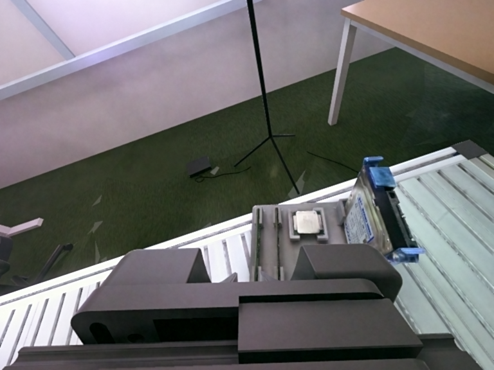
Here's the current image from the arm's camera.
- What forward distance along the approach axis separates the fingertips from the silver processor near (300, 221)?
- Roughly 181 millimeters.
- What forward distance along the approach axis separates the fingertips from the hard drive near (385, 235)?
- Roughly 43 millimeters.
- What forward distance along the approach axis separates the fingertips from point (459, 248)?
- Roughly 112 millimeters.
